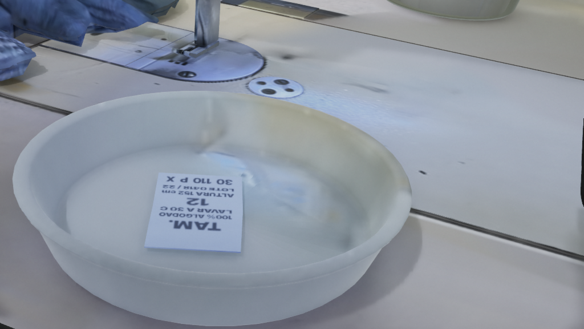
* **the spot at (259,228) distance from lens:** 8.2 inches.
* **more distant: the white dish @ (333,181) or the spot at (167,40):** The spot at (167,40).
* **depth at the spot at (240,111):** 9.8 inches.
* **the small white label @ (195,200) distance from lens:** 8.5 inches.
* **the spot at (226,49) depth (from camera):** 13.9 inches.
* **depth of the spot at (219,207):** 8.4 inches.
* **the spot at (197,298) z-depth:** 6.4 inches.
